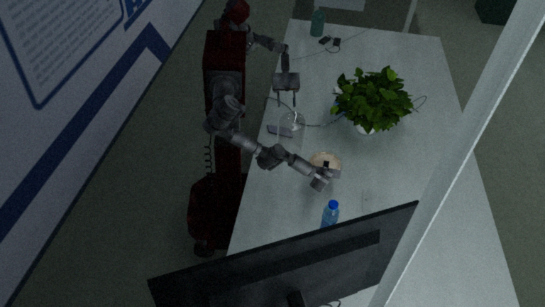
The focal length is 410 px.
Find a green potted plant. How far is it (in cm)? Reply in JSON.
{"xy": [386, 110], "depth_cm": 214.7}
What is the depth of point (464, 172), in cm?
217.6
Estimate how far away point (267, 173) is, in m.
2.087
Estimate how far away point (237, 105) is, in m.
1.502
